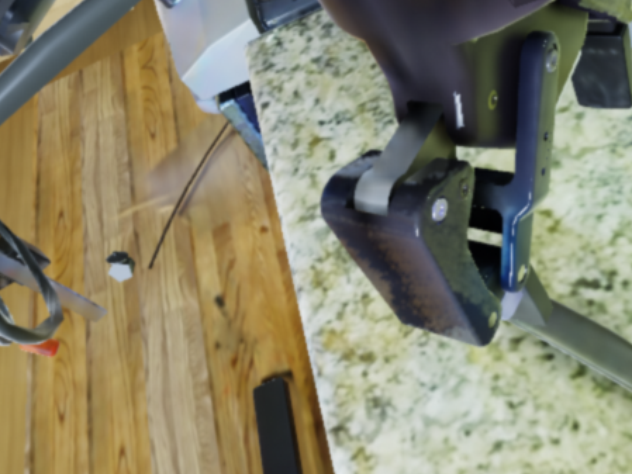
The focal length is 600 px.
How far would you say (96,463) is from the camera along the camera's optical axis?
150.4 cm

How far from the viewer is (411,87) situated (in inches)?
5.32

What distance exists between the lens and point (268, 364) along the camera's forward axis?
57.41 inches

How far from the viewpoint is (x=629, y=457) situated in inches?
11.22

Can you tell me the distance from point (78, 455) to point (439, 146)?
1632mm

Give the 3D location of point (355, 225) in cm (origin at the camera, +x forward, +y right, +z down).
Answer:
(13.1, 0.9, -0.2)

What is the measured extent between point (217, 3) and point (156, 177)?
1403 mm

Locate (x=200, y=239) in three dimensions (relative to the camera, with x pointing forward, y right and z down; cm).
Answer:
(174.4, -31.5, 1.4)

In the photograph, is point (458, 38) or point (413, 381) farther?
point (413, 381)

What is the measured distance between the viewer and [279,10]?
565 millimetres

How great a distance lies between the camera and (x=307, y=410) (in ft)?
4.458

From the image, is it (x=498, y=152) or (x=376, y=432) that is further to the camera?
(x=498, y=152)

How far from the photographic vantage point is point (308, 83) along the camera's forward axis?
515 mm

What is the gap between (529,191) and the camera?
149 mm

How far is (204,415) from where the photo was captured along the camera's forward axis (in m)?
1.455

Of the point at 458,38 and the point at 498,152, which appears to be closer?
the point at 458,38

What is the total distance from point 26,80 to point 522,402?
29.6cm

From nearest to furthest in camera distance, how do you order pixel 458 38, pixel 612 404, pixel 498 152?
pixel 458 38 → pixel 612 404 → pixel 498 152

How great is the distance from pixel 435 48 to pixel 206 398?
1452mm

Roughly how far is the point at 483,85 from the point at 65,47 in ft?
0.265

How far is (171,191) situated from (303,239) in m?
1.510

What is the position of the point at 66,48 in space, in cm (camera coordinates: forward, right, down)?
(10.0, -3.7, -2.8)

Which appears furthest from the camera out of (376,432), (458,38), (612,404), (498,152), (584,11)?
(498,152)
